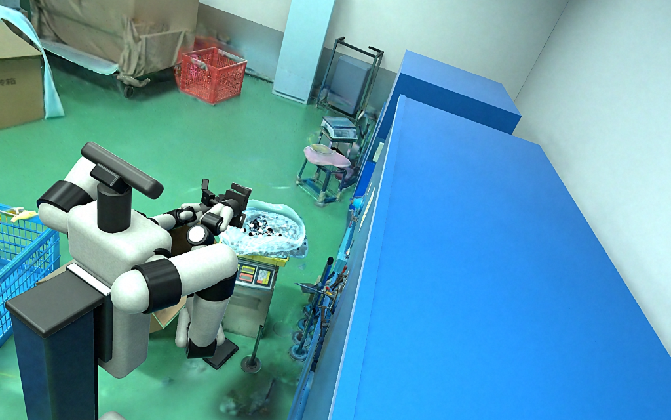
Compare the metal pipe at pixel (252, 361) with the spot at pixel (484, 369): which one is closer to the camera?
The spot at pixel (484, 369)
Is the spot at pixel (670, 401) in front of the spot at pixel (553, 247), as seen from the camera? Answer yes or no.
Yes
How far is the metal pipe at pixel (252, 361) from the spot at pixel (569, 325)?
5.1 ft
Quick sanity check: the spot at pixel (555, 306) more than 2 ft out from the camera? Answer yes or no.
Yes
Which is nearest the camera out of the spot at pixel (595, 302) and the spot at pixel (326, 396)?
The spot at pixel (326, 396)
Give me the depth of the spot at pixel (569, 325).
4.0 ft
